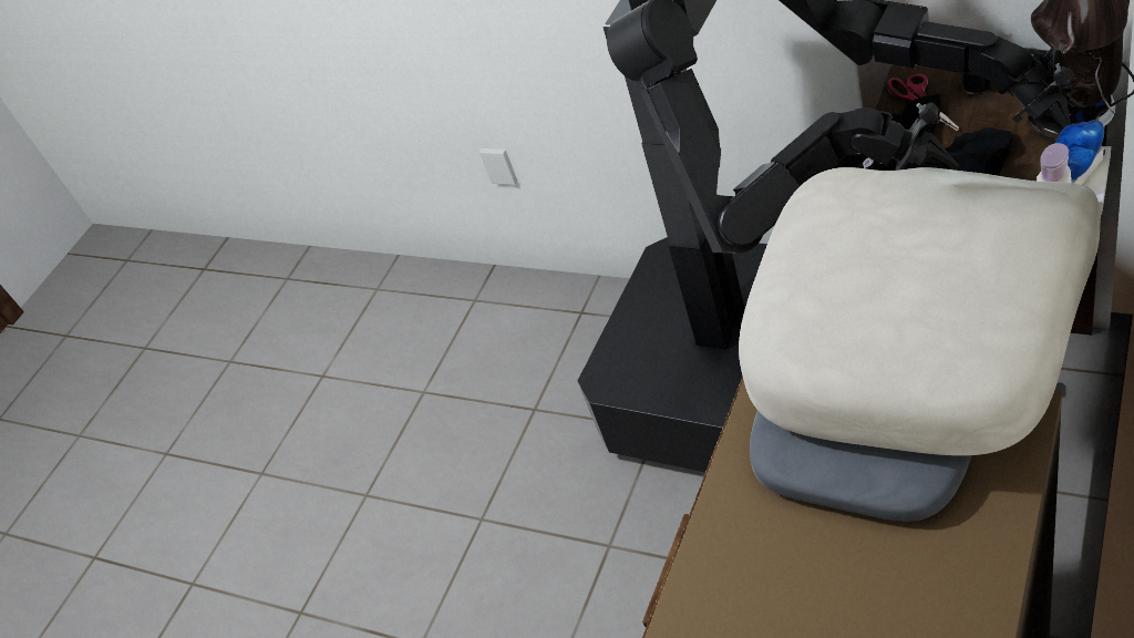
Give me the width of the cream pillow, please.
Options: 0.96 m | 0.47 m | 0.67 m
=> 0.47 m
Estimate depth: the cream pillow.
Options: 1.77 m | 0.91 m
=> 1.77 m
